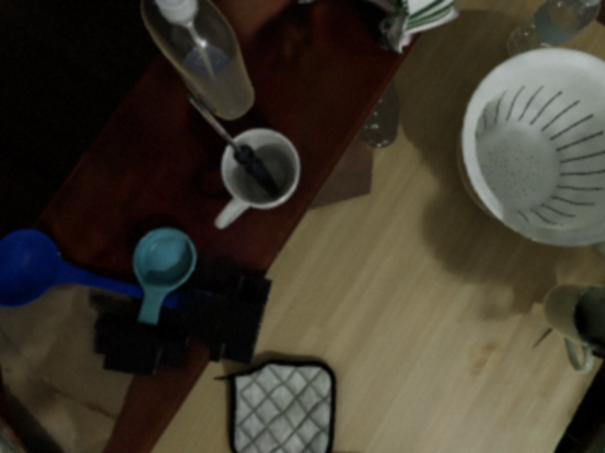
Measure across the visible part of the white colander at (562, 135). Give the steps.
True size ≈ 26.5 cm
Endpoints: (562, 48), (562, 246)
Size in pixels = 246 - 48 = 198 px
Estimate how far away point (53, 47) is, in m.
1.668
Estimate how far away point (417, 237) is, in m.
0.754
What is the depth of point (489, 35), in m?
0.792
